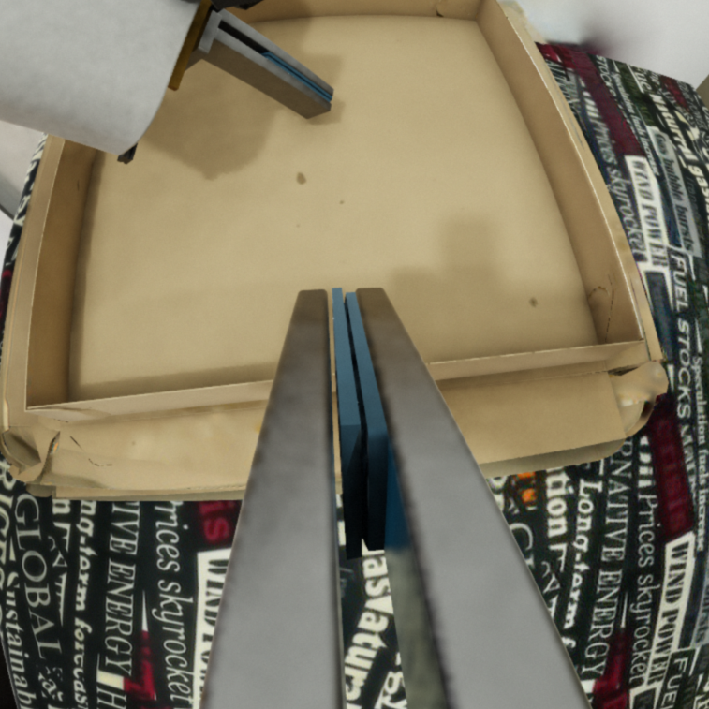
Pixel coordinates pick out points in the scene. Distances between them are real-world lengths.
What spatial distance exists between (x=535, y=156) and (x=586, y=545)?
264 mm

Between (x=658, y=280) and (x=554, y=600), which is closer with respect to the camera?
(x=554, y=600)

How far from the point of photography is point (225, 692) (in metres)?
0.019

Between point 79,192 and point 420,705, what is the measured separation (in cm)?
30.5

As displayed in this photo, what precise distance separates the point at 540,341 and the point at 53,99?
0.832ft

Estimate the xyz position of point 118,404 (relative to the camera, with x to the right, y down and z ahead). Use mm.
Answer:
(-109, 22, 187)

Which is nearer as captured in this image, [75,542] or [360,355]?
[360,355]

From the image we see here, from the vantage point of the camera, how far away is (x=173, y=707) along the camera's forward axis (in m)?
0.215

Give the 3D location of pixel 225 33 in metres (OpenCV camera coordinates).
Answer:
(-0.063, -0.158, 0.176)

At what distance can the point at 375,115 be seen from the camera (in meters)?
0.269

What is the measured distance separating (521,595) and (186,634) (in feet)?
0.941

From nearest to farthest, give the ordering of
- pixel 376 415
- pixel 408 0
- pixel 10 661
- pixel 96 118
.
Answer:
1. pixel 376 415
2. pixel 96 118
3. pixel 10 661
4. pixel 408 0

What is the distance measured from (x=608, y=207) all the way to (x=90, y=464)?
0.348 m

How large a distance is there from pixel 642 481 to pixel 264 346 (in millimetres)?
273

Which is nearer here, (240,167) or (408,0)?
(240,167)

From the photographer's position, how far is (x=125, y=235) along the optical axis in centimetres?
24.0

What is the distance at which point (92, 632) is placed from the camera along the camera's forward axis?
0.224 metres

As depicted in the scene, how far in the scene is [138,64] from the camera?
0.134 metres

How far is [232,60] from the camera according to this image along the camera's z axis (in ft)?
0.624

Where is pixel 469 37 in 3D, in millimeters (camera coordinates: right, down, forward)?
(95, -263, 301)

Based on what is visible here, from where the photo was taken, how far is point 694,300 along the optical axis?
0.306 meters

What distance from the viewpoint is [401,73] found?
283 mm

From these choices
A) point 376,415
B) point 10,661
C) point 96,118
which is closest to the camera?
point 376,415
